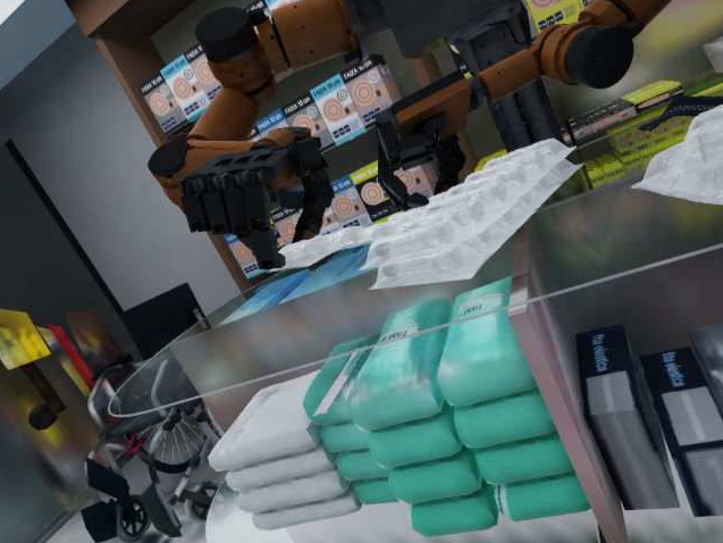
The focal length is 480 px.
Query: How much more distant from the viewpoint is the spot at pixel (234, 445) than the spot at pixel (516, 443), in mm?
Result: around 153mm
Query: how far the pale wrapped packs located at (295, 459) from the spot at pixel (509, 344)
Measure in mm.
Result: around 306mm
Query: What's the distance from my viewpoint to the pale wrapped packs located at (295, 459), in mm?
Result: around 570mm
Query: What depth would a depth sensor at the camera report for the spot at pixel (521, 406), in mm?
Result: around 412mm
Query: What's the camera's distance to the spot at pixel (509, 344), in mm?
Result: around 407mm
Query: Which is further into the scene, the spot at pixel (139, 308) or the spot at pixel (627, 358)?
Result: the spot at pixel (139, 308)
Query: Measure how far the spot at pixel (234, 445) and the spot at pixel (139, 308) are from each other. Measure in mm.
Result: around 1954mm
Query: How far off is the spot at pixel (463, 334) from the spot at pixel (516, 443), in mm?
Result: around 109mm
